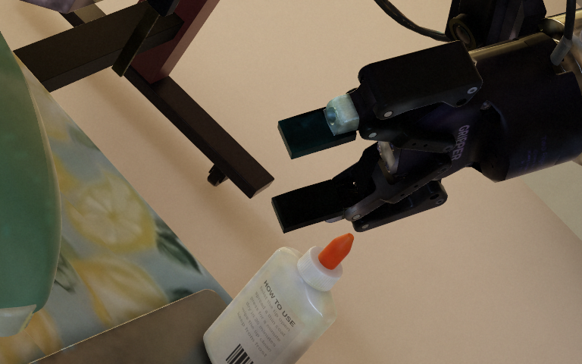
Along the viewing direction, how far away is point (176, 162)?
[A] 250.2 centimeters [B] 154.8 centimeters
[A] 250.2 centimeters

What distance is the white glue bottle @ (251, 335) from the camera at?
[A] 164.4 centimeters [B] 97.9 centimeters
[B] 97.9 centimeters

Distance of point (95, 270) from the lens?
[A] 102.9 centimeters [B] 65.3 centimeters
[A] 102.9 centimeters

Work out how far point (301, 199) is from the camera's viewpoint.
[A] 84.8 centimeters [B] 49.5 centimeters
[A] 84.8 centimeters

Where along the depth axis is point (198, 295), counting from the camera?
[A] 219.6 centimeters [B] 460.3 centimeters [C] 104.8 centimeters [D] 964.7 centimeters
[C] 104.8 centimeters

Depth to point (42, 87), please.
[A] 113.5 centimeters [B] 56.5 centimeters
[A] 113.5 centimeters

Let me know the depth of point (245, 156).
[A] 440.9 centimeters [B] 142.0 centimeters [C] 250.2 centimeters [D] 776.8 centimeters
[C] 250.2 centimeters

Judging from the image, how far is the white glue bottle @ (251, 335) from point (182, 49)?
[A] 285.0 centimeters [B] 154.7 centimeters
[B] 154.7 centimeters

